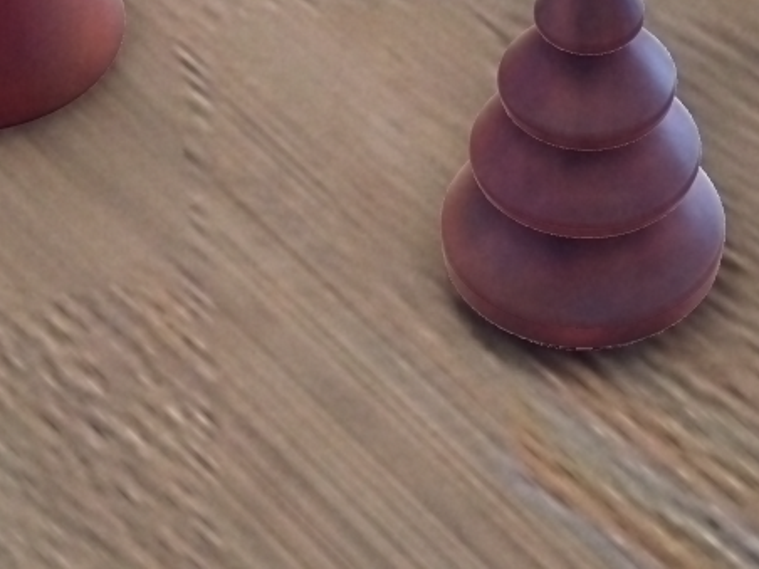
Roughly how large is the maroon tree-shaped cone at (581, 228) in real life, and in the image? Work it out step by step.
Physical size ≈ 4.0 cm
Endpoints: (517, 35), (620, 345)
Apparent size = √((620 - 517)² + (345 - 35)²) = 327 px
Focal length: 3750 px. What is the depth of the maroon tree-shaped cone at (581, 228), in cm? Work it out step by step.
Depth = focal length · physical size / apparent size = 3750 · 4.0 / 327 = 45.9 cm
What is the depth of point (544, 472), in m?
0.44
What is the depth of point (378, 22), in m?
0.49
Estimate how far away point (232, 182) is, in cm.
47.4
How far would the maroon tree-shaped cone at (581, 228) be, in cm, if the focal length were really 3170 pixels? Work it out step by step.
Depth = focal length · physical size / apparent size = 3170 · 4.0 / 327 = 38.8 cm
